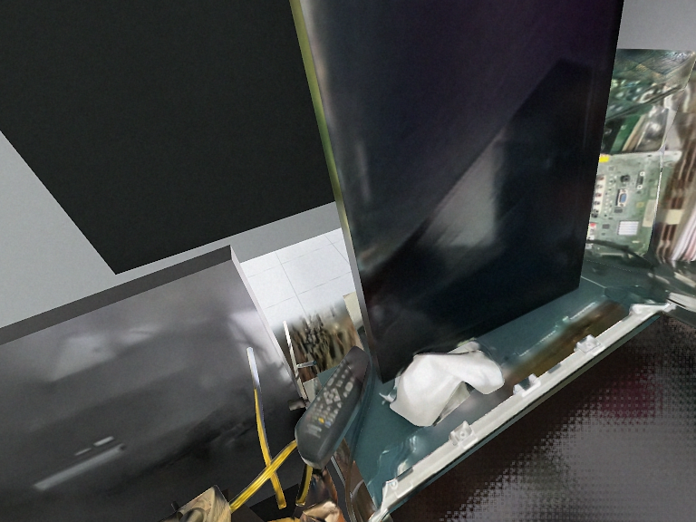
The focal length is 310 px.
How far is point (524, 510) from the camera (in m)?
0.292
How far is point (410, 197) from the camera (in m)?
0.379
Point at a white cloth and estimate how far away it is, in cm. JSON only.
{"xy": [420, 401], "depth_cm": 42.5}
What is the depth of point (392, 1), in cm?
29.2
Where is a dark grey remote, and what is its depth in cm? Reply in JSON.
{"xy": [319, 417], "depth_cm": 43.8}
